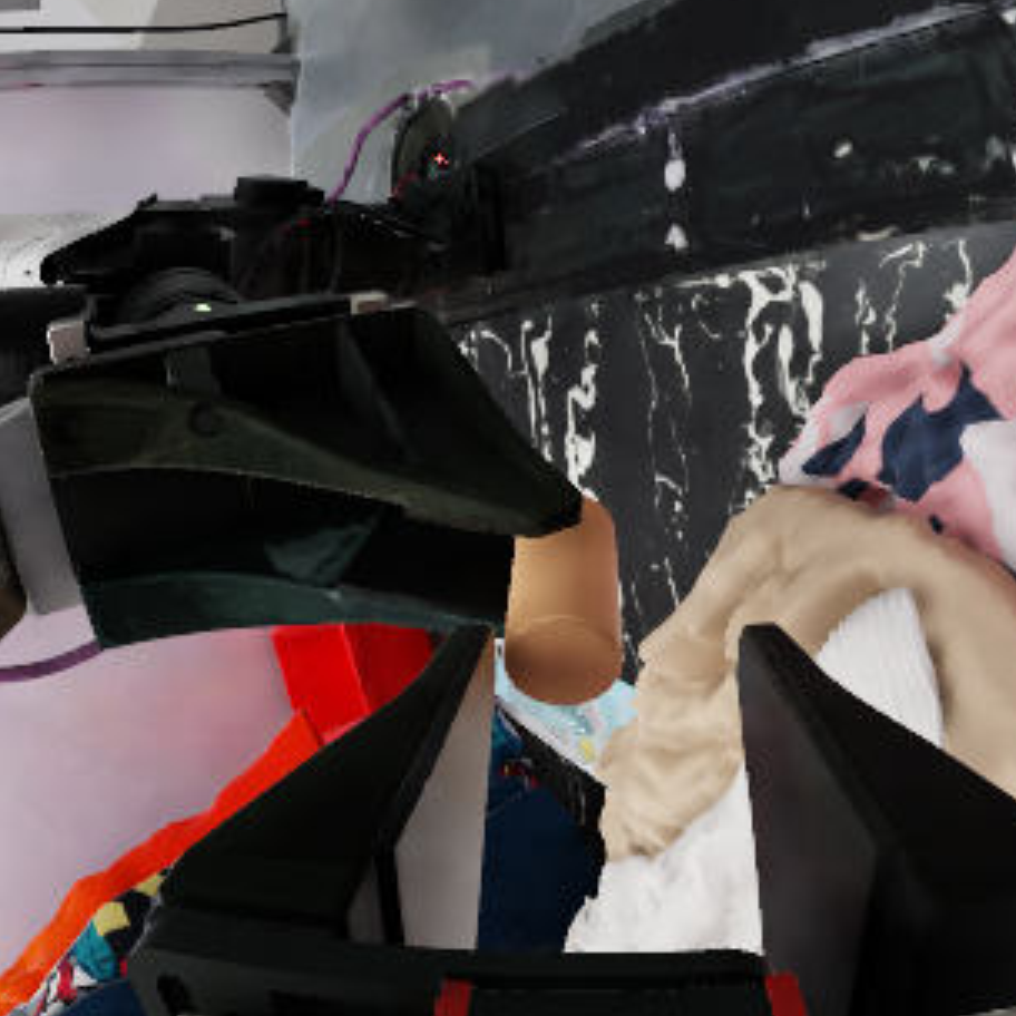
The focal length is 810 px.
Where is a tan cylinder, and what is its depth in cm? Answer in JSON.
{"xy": [556, 589], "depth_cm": 13.9}
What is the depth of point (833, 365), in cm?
29.8
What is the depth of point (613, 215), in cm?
38.4
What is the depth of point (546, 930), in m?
0.435
